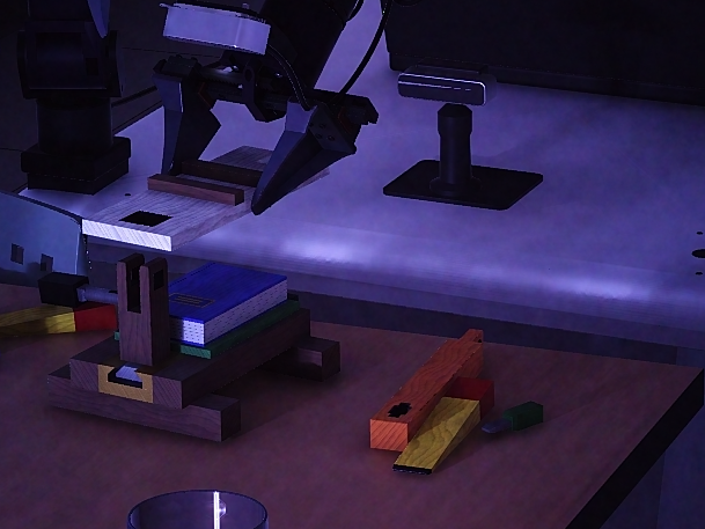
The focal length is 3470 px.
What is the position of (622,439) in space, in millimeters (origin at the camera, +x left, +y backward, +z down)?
(-177, -2277, 115)

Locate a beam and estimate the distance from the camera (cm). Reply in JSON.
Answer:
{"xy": [419, 390], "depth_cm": 231.0}

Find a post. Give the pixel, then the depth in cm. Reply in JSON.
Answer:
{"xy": [145, 338], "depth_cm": 229.5}

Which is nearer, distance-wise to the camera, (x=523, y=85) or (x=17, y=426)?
(x=17, y=426)

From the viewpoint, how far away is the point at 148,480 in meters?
2.224

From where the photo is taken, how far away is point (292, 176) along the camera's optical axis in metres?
2.342

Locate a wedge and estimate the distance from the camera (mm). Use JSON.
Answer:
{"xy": [472, 398], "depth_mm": 2308}

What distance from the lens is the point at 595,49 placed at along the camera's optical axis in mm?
3000

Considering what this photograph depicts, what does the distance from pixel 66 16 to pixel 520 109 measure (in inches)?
17.73

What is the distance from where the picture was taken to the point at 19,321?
248.2 cm

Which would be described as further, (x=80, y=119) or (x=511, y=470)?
(x=80, y=119)

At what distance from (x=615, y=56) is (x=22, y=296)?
67.1 centimetres

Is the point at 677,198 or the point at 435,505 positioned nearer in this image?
the point at 435,505

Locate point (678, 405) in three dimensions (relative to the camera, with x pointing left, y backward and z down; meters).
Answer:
(-0.221, -2.348, 0.096)

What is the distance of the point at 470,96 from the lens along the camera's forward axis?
2.725 meters

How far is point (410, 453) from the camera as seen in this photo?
2246 millimetres

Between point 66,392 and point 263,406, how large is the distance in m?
0.133

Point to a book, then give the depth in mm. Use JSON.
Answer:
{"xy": [229, 298], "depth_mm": 2352}

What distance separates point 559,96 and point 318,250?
0.413 meters

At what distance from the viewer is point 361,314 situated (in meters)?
2.853

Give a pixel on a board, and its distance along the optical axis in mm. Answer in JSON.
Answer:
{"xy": [206, 193], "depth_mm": 2310}

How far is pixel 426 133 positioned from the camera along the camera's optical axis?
2938 millimetres
